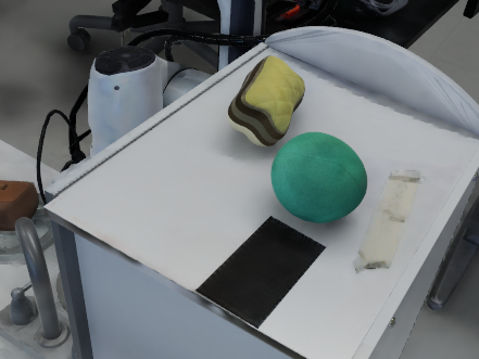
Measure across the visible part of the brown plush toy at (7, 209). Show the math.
True span: about 7.3 cm
Endpoints: (7, 180), (7, 231)
Span in the image = 231 - 180 = 51 px
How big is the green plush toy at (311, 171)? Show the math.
True span: about 6.9 cm
Endpoints: (284, 144), (352, 212)
Span in the image = sqrt((352 - 284)^2 + (212 - 144)^2) = 96 px
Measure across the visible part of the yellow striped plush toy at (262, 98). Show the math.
True span: about 4.7 cm
Endpoints: (242, 86), (291, 115)
Span in the image = sqrt((291 - 242)^2 + (115 - 86)^2) = 57 px
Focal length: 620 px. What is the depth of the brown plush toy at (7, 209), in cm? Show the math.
Depth = focal length * true span / span in the image = 620 * 7.3 / 51 = 88.7 cm
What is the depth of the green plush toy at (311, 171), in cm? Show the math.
Depth = focal length * true span / span in the image = 620 * 6.9 / 96 = 44.6 cm
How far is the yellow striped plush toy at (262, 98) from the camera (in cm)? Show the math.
Depth = focal length * true span / span in the image = 620 * 4.7 / 57 = 51.1 cm
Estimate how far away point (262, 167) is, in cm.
50.1
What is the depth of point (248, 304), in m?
0.399
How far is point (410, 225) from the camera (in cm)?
47.9
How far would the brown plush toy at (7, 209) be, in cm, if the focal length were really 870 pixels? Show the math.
Depth = focal length * true span / span in the image = 870 * 7.3 / 51 = 124.5 cm
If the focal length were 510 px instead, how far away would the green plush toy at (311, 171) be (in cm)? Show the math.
Depth = focal length * true span / span in the image = 510 * 6.9 / 96 = 36.7 cm
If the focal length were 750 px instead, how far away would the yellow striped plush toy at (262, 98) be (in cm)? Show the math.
Depth = focal length * true span / span in the image = 750 * 4.7 / 57 = 61.8 cm
